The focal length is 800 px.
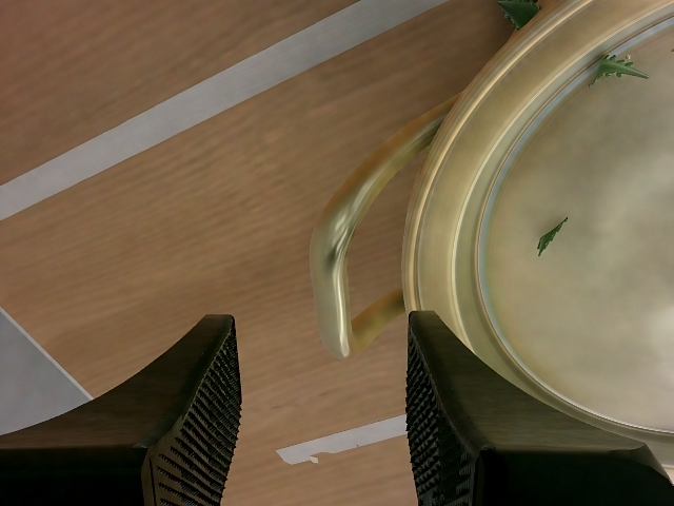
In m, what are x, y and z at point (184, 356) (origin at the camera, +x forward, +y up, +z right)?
(0.130, -0.017, -0.025)

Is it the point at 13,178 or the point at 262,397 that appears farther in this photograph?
the point at 262,397

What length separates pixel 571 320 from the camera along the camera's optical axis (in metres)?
0.20

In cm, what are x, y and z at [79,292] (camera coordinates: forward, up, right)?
(31.1, -1.5, -10.0)

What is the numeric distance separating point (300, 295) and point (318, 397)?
0.185ft

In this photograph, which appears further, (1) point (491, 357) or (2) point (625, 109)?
(1) point (491, 357)

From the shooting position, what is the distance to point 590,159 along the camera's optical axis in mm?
174

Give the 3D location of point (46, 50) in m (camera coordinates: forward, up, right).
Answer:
(0.248, 0.063, -0.090)

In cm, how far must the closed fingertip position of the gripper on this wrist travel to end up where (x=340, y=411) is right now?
18.2

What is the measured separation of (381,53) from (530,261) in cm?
8.2

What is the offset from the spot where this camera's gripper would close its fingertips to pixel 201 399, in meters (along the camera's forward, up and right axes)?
(-0.036, 0.000, -0.018)

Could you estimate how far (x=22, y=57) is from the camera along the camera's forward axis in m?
0.25

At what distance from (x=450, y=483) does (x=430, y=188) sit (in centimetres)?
8.3

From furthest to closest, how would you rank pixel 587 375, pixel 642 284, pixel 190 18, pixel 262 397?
pixel 262 397, pixel 190 18, pixel 587 375, pixel 642 284

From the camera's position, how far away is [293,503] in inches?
15.03

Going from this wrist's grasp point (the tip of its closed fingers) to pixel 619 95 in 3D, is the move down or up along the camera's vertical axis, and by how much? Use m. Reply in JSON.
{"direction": "up", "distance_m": 0.056}

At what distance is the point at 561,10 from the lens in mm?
150

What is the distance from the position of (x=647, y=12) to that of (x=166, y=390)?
0.368ft

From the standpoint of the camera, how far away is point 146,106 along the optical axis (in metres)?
0.26

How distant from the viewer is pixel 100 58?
0.25 m

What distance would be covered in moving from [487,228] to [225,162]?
106 mm

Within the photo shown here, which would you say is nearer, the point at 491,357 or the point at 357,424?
the point at 491,357

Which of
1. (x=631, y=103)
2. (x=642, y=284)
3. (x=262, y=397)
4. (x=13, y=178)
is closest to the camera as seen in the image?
(x=631, y=103)

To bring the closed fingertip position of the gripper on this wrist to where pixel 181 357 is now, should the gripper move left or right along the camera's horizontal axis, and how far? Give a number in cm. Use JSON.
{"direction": "left", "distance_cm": 2.2}

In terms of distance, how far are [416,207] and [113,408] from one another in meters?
0.09

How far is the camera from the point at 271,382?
13.02 inches

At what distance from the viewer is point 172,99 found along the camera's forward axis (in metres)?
0.25
